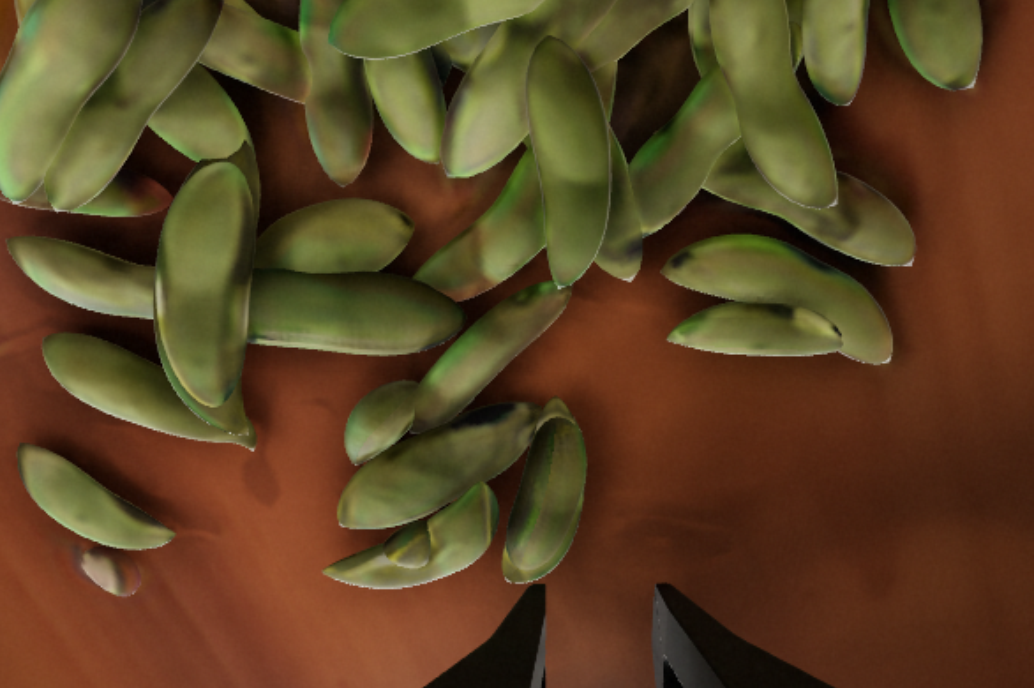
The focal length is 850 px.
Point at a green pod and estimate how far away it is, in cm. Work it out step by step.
Pixel: (224, 194)
Endpoints: (197, 415), (211, 159)
Size in the image = sqrt((211 - 197)**2 + (415 - 159)**2) = 256 px
Physical size ~ 4.2 cm
Distance from the camera = focal length * physical size / size in the image = 850 * 4.2 / 256 = 13.9 cm
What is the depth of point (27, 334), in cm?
14.8
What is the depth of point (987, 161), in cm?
13.9
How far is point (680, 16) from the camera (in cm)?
13.0
